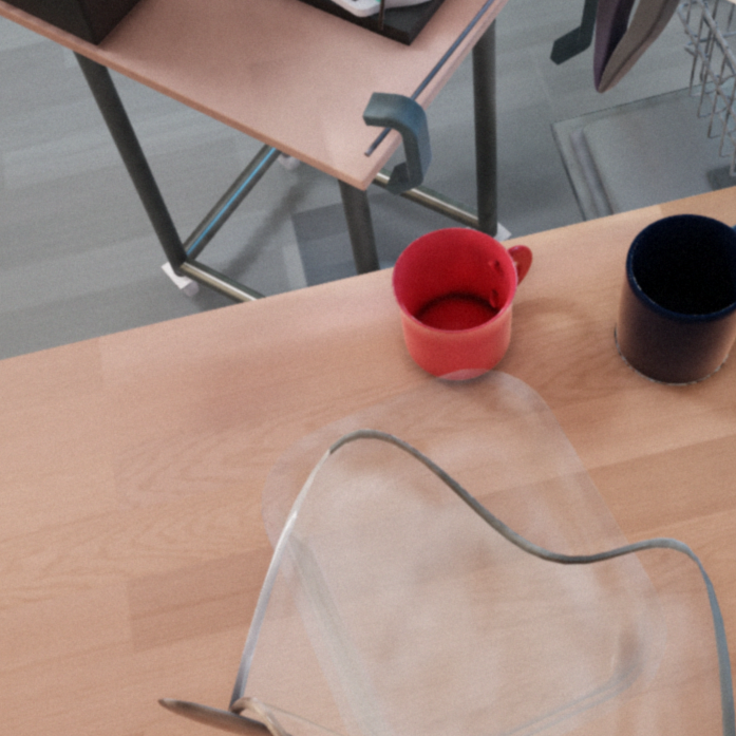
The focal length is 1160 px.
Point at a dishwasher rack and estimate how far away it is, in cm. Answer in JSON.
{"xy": [718, 83], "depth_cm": 120.1}
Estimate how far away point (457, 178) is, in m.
2.082
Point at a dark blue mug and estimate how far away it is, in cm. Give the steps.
Location: (678, 258)
Edges: (682, 384), (685, 214)
Span in the image = sqrt((685 - 682)^2 + (384 - 214)^2) = 170 px
Actual span ≈ 12.1 cm
Distance from the camera = focal length * actual span / span in the image = 1160 * 12.1 / 170 = 82.6 cm
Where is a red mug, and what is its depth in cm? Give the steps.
Location: (461, 287)
Edges: (432, 374), (472, 229)
Span in the image = sqrt((472 - 432)^2 + (374 - 229)^2) = 150 px
Actual span ≈ 11.0 cm
Distance from the camera = focal length * actual span / span in the image = 1160 * 11.0 / 150 = 85.1 cm
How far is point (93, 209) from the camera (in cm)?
213.7
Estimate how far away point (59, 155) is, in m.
2.212
